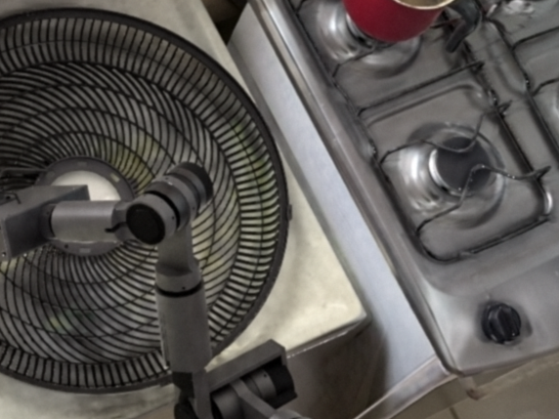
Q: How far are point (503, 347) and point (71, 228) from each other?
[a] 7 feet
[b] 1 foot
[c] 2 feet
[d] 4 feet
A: [c]
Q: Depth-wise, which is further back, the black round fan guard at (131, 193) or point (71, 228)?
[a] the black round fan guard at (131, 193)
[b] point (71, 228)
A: [a]
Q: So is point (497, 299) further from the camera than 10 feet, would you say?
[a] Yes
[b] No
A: [b]
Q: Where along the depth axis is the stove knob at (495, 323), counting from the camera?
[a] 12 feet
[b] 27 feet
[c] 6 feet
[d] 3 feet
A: [c]
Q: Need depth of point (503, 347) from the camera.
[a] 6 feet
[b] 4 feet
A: [a]
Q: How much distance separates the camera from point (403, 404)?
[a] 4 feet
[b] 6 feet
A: [b]
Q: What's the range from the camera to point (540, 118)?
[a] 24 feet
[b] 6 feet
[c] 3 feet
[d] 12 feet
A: [b]
